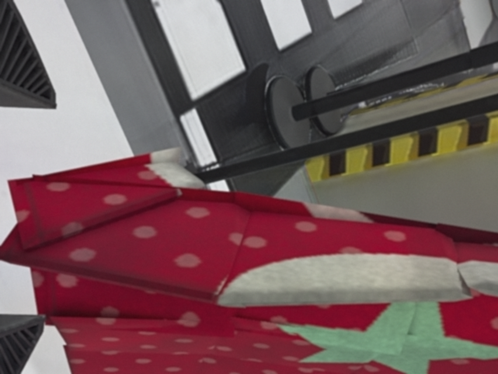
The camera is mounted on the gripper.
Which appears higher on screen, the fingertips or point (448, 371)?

In the picture, the fingertips appear higher than point (448, 371).

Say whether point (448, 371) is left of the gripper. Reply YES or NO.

NO

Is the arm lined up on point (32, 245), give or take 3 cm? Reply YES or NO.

YES

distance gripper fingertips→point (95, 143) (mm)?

The fingertips are 406 mm from point (95, 143).

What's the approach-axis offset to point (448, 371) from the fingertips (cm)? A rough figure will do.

Approximately 15 cm.

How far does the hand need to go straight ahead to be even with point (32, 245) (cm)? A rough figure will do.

Close to 3 cm.

